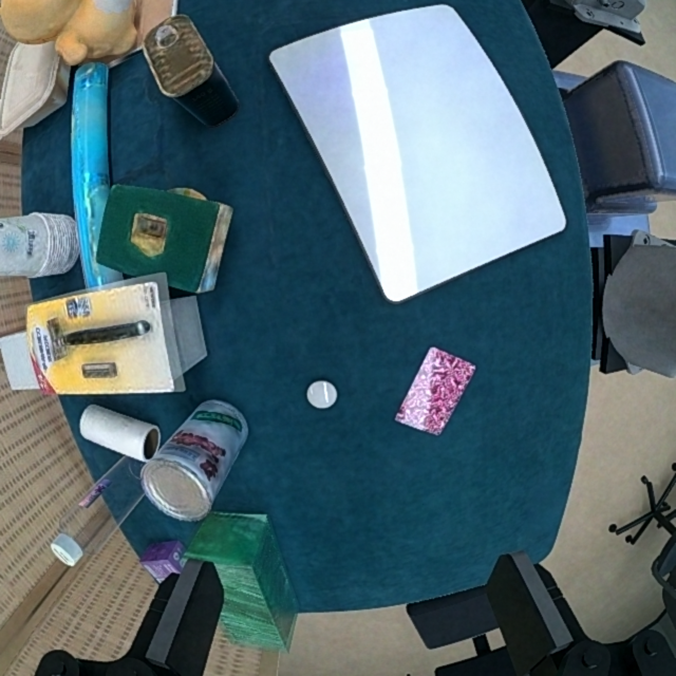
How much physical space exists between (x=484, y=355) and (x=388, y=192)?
0.627ft

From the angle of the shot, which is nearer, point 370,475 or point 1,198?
point 370,475

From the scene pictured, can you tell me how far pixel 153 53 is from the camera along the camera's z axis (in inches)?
7.24

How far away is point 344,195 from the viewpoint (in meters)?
0.290

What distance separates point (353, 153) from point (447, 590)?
62.8cm

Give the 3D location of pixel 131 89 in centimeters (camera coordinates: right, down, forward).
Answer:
(-24.3, -29.3, 26.2)

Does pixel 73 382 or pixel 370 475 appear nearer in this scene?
pixel 73 382

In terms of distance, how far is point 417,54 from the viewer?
0.251 meters

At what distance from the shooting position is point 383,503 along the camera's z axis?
0.371 m

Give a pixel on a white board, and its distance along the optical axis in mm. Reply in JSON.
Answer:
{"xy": [411, 90], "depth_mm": 263}

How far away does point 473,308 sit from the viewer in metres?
0.317

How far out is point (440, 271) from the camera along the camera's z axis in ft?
0.999

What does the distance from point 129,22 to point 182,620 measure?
1.644 ft

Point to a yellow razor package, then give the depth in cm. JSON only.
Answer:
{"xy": [136, 336], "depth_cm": 24.4}

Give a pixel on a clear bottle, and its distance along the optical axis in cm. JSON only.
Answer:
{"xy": [126, 491], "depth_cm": 30.4}

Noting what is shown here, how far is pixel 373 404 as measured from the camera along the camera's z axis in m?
0.341

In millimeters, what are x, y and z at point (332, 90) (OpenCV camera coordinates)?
(-6, -242, 264)

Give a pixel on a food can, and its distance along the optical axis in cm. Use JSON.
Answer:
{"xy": [188, 468], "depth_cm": 22.6}

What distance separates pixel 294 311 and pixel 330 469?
18.3 centimetres

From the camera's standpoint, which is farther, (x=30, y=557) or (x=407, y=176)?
(x=30, y=557)

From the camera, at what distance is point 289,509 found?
0.376 meters
